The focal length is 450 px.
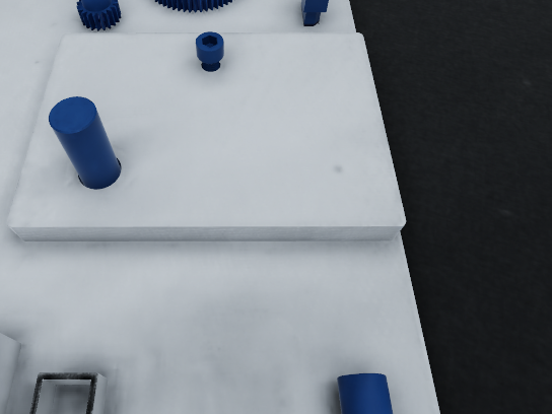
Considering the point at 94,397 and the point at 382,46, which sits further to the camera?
the point at 382,46

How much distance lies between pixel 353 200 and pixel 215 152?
58 mm

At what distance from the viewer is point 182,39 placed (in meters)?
0.209

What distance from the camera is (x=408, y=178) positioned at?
20.8 centimetres

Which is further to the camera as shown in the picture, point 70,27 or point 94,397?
point 70,27

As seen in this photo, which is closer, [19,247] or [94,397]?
[94,397]

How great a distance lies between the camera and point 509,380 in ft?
0.567

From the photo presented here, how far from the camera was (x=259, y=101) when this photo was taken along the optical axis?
0.640 feet

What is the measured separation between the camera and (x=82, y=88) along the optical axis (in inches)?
7.49

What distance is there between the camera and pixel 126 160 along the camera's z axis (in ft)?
0.576

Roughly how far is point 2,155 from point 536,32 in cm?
28.8

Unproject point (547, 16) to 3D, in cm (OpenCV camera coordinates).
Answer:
(15.6, -11.2, 26.7)

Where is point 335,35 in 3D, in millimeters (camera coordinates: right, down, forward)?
(29, -86, 218)

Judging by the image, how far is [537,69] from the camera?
0.246 m

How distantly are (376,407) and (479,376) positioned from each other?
0.166 feet

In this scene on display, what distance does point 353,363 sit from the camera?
163 mm
